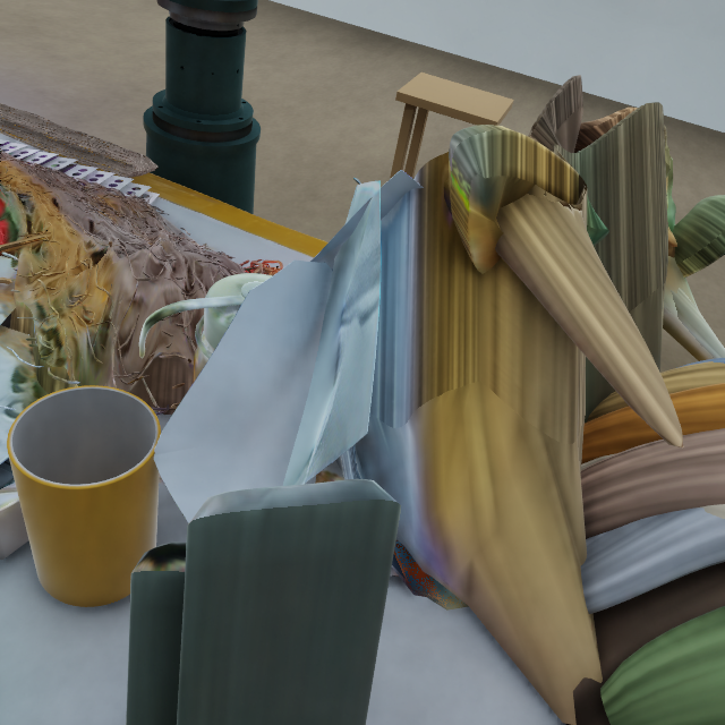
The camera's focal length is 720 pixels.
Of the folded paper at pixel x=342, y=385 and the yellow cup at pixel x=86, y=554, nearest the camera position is the folded paper.
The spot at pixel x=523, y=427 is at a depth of 46 centimetres.
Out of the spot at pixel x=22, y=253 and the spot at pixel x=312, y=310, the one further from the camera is the spot at pixel x=22, y=253.
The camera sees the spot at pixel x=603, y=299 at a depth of 39 centimetres.
